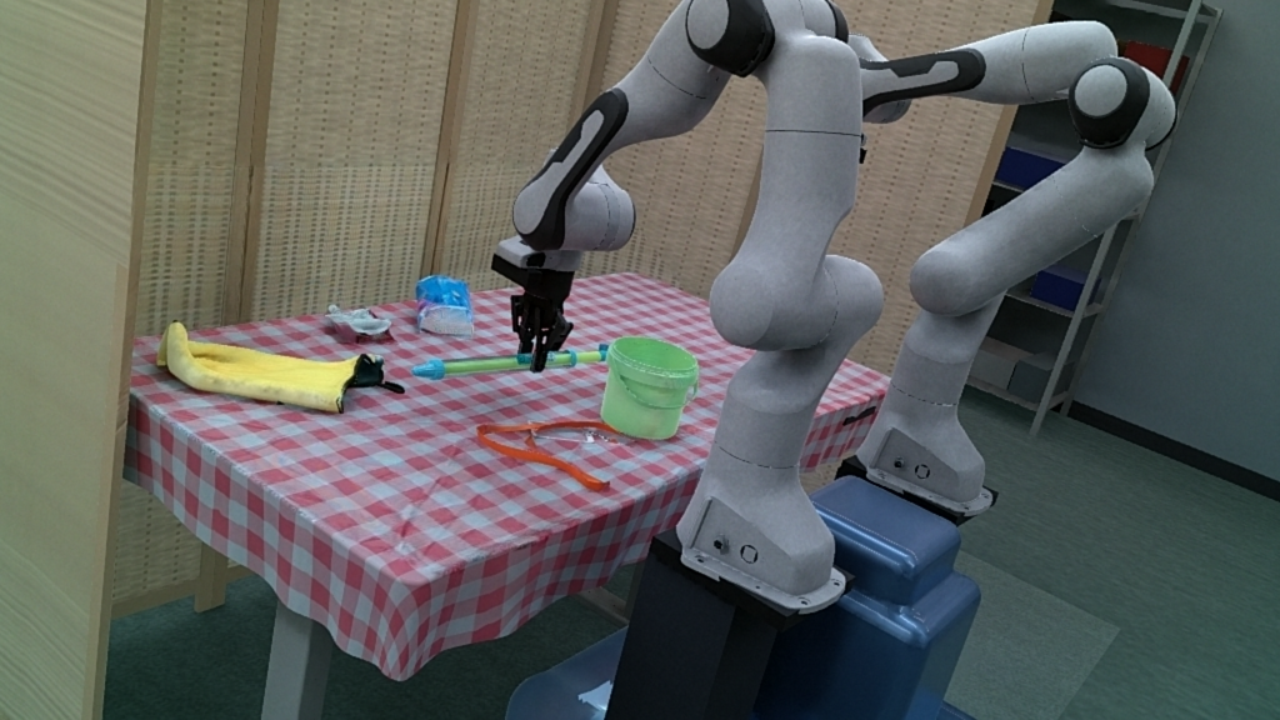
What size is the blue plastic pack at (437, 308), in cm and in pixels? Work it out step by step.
Physical size: about 9.3 cm
Edges: (417, 308), (471, 308)
Apparent size = 471 - 417 = 54 px
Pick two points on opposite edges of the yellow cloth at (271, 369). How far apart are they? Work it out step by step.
Physical size: about 34.4 cm
Edges: (158, 350), (404, 393)
Apparent size = sqrt((404 - 158)^2 + (393 - 350)^2) = 250 px
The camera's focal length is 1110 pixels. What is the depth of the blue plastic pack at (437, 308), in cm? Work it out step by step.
Distance from the camera = focal length * physical size / apparent size = 1110 * 9.3 / 54 = 191.2 cm
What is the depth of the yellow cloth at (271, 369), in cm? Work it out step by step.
Distance from the camera = focal length * physical size / apparent size = 1110 * 34.4 / 250 = 152.7 cm
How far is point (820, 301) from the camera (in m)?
1.245
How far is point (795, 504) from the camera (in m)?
1.336
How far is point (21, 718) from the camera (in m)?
1.741
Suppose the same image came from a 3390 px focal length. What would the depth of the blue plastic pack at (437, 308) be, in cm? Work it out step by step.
Distance from the camera = focal length * physical size / apparent size = 3390 * 9.3 / 54 = 583.8 cm
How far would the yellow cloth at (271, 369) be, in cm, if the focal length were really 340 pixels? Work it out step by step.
Distance from the camera = focal length * physical size / apparent size = 340 * 34.4 / 250 = 46.8 cm
